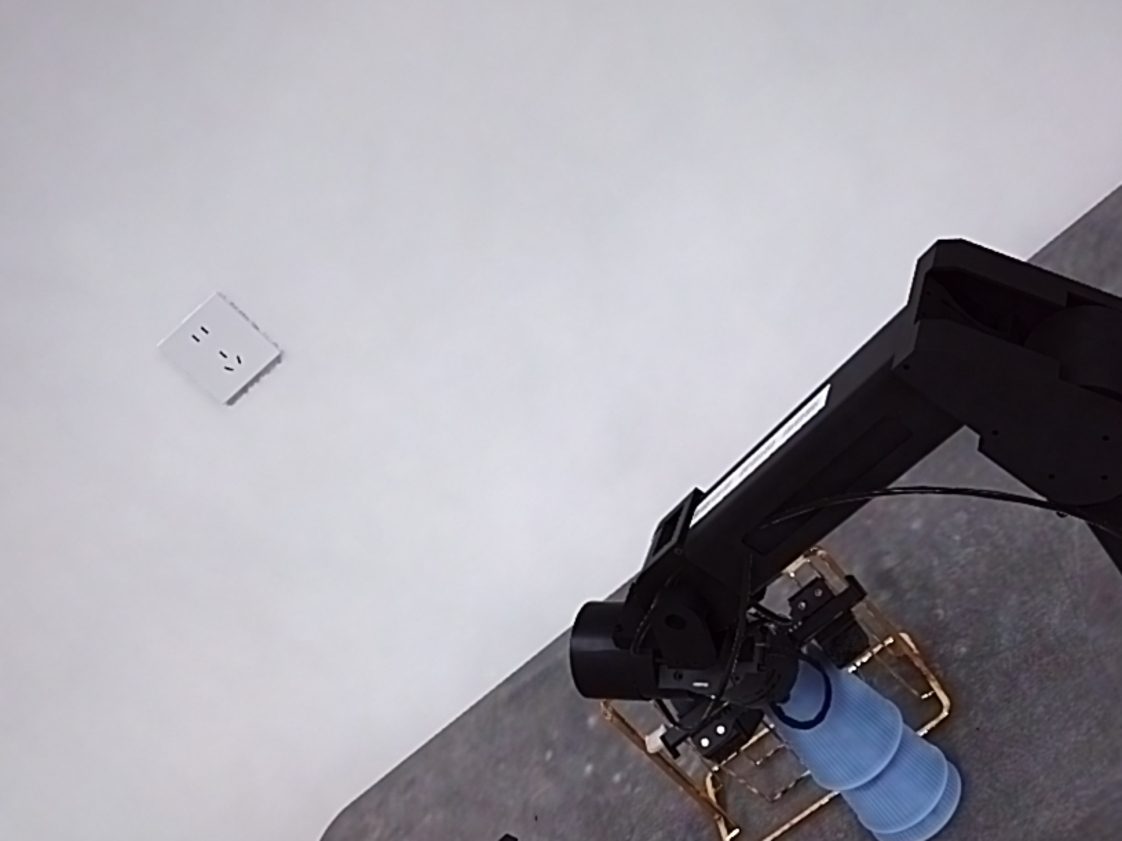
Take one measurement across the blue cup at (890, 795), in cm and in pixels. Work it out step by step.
Real size: about 8.3 cm
Endpoints: (863, 825), (936, 747)
Size in pixels = sqrt((936 - 863)^2 + (825 - 747)^2) = 107 px
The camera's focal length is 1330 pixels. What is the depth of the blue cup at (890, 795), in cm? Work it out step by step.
Distance = focal length * real size / size in pixels = 1330 * 8.3 / 107 = 103.2 cm
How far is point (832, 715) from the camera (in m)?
0.96
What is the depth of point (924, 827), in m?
1.02
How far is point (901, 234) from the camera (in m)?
1.46
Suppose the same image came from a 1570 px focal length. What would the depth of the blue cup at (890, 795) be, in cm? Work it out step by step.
Distance = focal length * real size / size in pixels = 1570 * 8.3 / 107 = 121.8 cm
